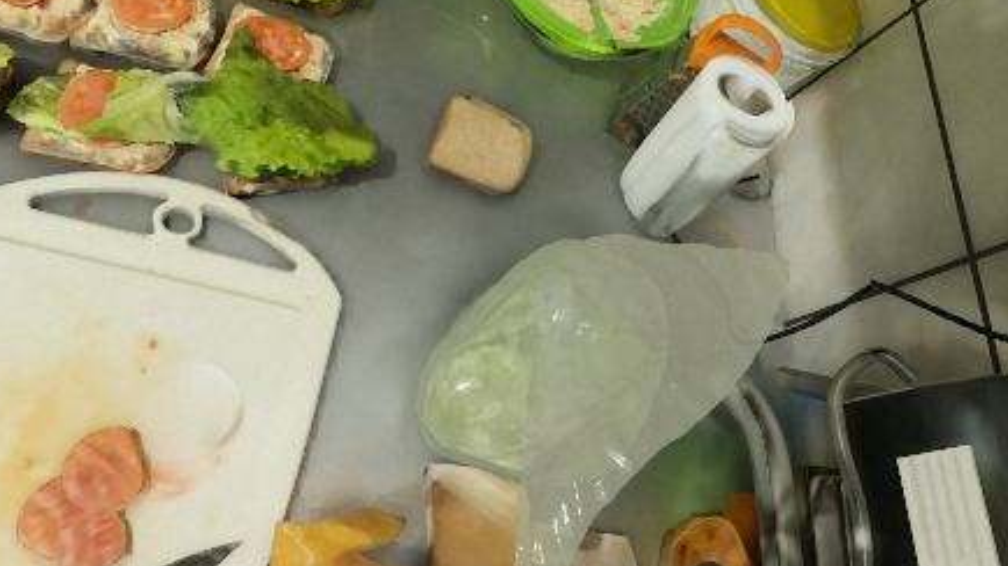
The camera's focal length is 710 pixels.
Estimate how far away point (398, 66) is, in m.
0.738
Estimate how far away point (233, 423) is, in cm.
53.9
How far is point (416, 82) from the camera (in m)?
0.742
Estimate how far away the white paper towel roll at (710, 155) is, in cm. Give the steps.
True size: about 9.8 cm
Endpoints: (666, 111), (738, 183)
Size in the image = sqrt((738 - 666)^2 + (183 - 111)^2) = 102 px
Distance = focal length * true size / size in the image = 710 * 9.8 / 102 = 68.2 cm
